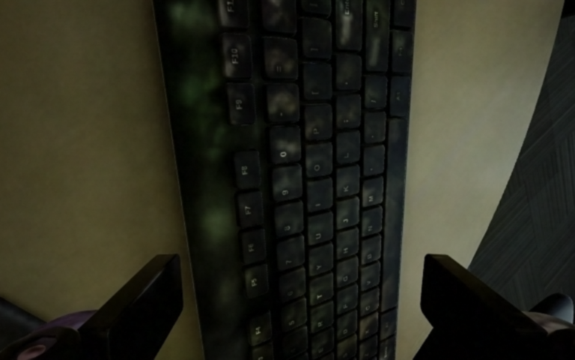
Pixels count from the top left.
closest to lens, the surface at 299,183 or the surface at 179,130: the surface at 179,130
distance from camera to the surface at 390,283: 18.4 cm
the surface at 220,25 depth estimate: 10.5 cm
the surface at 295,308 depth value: 14.9 cm
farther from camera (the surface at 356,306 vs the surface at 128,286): the surface at 356,306
